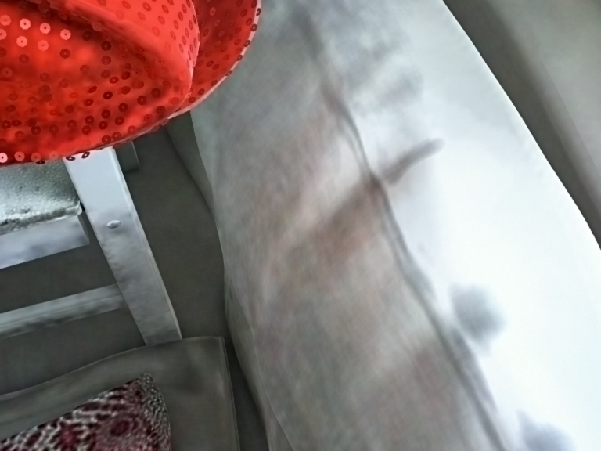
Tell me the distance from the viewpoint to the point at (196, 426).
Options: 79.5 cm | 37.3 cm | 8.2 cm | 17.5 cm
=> 79.5 cm
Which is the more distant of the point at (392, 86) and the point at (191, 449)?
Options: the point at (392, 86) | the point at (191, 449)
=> the point at (191, 449)
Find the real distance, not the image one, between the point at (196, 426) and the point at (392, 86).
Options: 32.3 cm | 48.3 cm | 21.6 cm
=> 32.3 cm
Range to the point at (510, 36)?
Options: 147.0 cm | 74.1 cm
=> 74.1 cm
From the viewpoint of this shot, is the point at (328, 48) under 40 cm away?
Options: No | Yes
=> No
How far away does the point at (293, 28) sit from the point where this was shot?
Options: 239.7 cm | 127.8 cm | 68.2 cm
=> 68.2 cm
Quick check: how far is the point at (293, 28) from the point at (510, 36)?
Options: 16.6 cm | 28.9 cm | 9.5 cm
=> 16.6 cm
